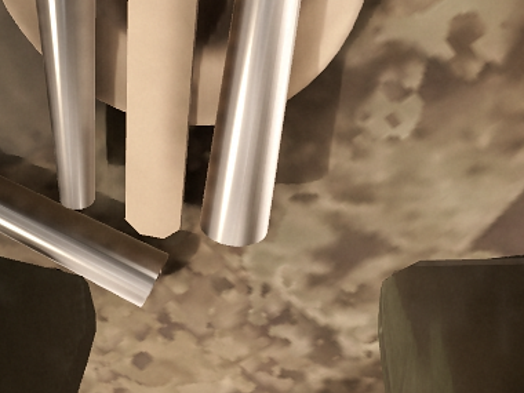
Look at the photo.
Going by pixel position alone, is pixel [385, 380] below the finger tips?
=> Yes.
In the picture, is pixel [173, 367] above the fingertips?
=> No.
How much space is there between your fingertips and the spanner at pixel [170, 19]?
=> 9.3 cm.
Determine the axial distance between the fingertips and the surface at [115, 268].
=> 8.8 cm.
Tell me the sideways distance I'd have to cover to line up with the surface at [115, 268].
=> Left: 4.9 cm.
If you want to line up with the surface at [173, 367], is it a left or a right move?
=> Left.
